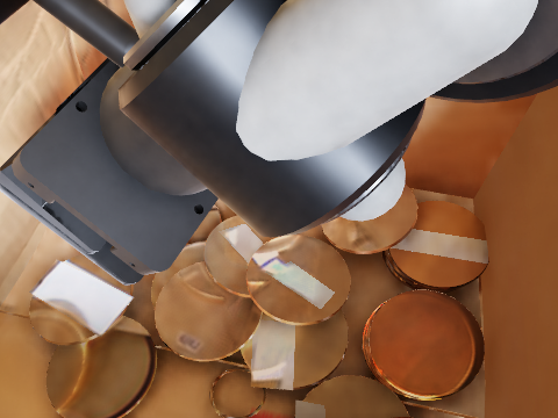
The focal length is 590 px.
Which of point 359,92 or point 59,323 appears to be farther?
point 59,323

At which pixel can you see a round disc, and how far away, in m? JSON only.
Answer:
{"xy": [452, 252], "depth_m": 0.279}

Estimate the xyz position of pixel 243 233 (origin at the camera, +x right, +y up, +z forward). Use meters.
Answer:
(-0.018, -0.013, 0.298)

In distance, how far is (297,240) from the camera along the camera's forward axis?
0.967ft

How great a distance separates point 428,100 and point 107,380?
193mm

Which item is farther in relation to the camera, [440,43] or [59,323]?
[59,323]

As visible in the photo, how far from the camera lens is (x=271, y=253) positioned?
0.947 feet

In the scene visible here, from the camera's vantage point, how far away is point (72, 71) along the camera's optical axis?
0.310 m

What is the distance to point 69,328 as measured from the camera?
28.0 cm

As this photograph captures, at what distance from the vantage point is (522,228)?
0.238 m

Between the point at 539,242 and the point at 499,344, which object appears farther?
the point at 499,344

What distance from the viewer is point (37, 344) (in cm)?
28.8

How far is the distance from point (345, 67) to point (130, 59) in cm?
5.1

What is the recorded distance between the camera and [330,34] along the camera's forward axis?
0.322ft

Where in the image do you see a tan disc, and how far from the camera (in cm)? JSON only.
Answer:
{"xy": [216, 324], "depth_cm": 27.3}

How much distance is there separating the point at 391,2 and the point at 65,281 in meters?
0.250

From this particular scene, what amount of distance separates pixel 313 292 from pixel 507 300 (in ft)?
0.283

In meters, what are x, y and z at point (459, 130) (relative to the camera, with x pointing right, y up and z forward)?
(0.087, 0.038, 0.279)

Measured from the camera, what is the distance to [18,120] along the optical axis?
27.6cm
